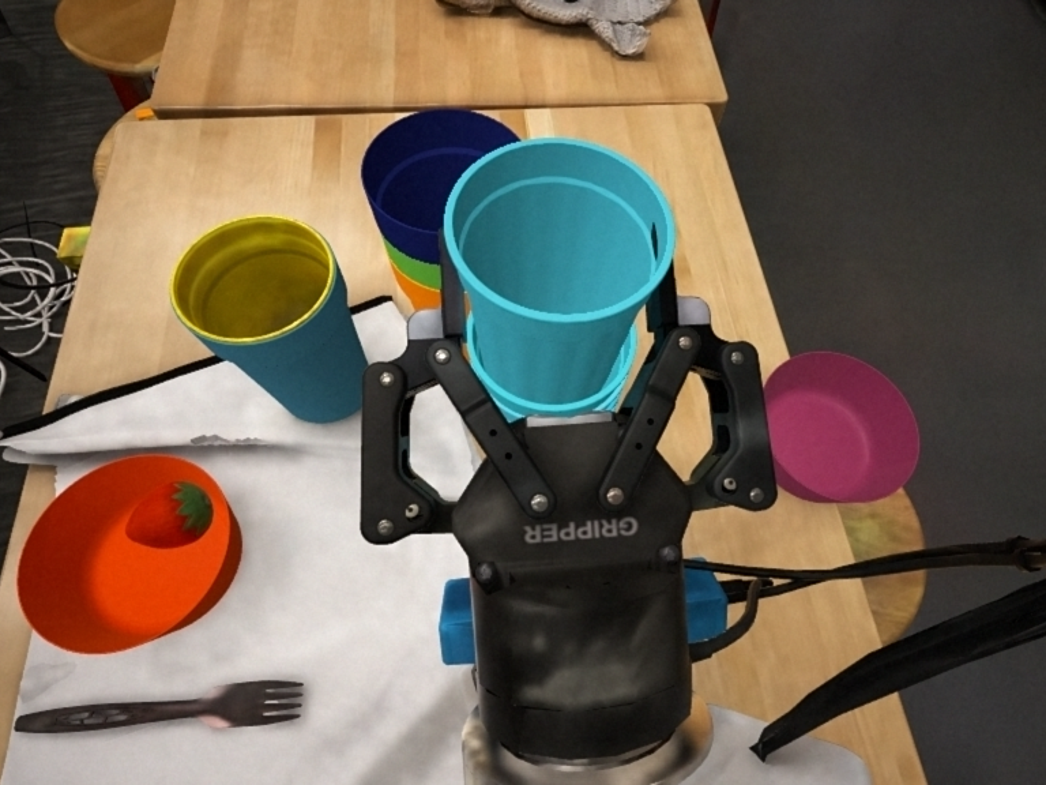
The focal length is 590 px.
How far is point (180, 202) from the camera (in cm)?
53.5
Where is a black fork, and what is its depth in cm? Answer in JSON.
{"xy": [241, 697], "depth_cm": 37.3}
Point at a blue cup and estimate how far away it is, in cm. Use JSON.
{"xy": [286, 370], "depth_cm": 35.1}
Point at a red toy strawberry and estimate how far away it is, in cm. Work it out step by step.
Location: (175, 525)
Edge pixels: (169, 482), (169, 549)
Size in the image = 549 − 482 = 67 px
Actual size ≈ 4.3 cm
Distance from the camera = focal length × actual size / size in the image = 590 × 4.3 / 67 = 37.9 cm
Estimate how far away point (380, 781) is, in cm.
34.8
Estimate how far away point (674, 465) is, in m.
0.46
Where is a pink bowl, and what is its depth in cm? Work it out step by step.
Location: (857, 414)
Edge pixels: (832, 353), (853, 502)
Size in the image = √((853 − 832)² + (502 − 353)²) = 150 px
Actual size ≈ 11.5 cm
Distance from the camera = focal length × actual size / size in the image = 590 × 11.5 / 150 = 45.2 cm
